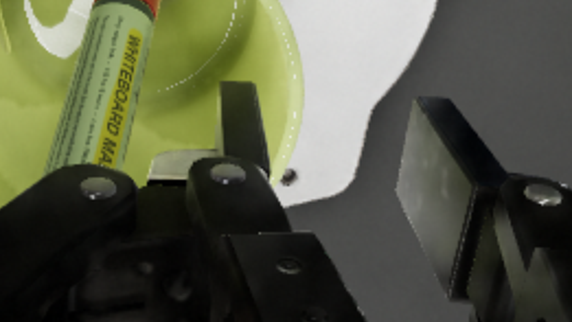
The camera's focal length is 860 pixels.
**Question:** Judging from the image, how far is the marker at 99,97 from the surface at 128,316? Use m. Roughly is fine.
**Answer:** roughly 0.09 meters

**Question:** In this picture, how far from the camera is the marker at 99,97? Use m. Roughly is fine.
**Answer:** 0.20 meters, roughly.

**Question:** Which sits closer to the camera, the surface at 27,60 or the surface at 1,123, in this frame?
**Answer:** The surface at 1,123 sits closer.

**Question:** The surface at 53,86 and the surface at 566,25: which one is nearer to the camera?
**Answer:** Pretty sure it's the surface at 53,86.

